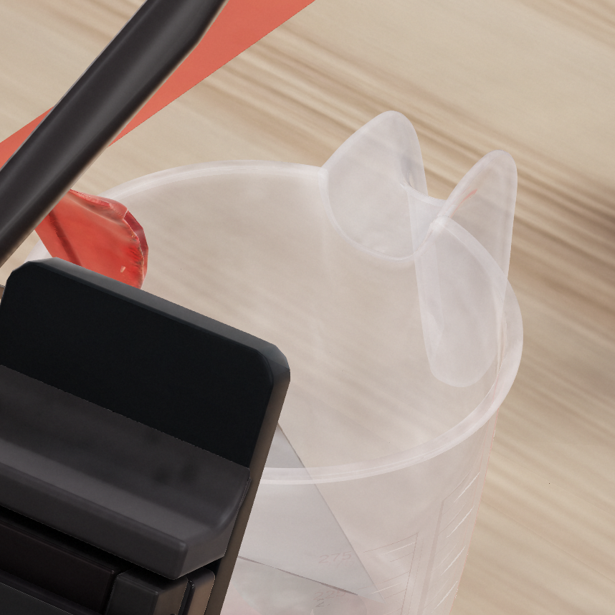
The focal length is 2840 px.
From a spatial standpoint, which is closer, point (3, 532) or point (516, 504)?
point (3, 532)

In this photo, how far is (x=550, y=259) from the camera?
67.1 cm

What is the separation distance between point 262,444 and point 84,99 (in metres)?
0.063

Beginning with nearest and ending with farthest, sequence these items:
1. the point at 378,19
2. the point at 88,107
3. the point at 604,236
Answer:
the point at 88,107, the point at 604,236, the point at 378,19

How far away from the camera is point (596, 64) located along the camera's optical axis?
72.8cm

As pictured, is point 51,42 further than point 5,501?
Yes

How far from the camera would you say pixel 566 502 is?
2.009 ft

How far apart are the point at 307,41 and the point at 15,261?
0.113m

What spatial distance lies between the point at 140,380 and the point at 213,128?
1.402 ft

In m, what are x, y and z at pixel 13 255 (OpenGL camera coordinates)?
(-0.069, 0.012, -0.661)

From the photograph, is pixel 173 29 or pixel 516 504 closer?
pixel 173 29

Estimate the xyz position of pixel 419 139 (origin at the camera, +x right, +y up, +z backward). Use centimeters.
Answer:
(2.8, 4.2, -70.1)

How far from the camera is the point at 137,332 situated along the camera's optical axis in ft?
0.902

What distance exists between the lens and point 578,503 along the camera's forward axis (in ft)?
2.009

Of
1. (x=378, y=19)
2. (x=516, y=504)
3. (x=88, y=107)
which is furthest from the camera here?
(x=378, y=19)

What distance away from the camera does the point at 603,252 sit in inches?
26.53

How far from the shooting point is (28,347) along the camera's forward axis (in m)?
0.279

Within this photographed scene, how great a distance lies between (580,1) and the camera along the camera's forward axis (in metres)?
0.748

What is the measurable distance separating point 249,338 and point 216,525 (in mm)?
18

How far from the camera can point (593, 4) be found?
2.451 feet

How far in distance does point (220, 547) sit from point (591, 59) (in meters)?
0.473

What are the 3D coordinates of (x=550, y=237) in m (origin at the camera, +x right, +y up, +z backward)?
(0.058, 0.017, -0.677)

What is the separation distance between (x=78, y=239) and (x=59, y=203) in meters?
0.012
